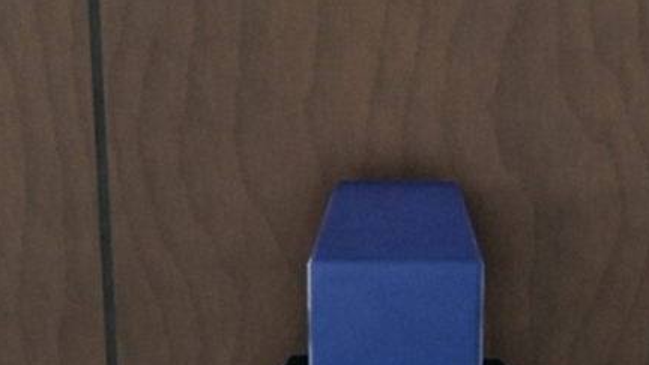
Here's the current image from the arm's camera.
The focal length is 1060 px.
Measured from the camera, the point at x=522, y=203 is 15 centimeters away.
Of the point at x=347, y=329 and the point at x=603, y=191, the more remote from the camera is the point at x=603, y=191.
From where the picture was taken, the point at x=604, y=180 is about 15 centimeters away.
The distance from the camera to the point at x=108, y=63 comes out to 15 centimeters.
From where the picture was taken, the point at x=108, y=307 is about 16 centimeters away.
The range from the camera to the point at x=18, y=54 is 15 centimeters.
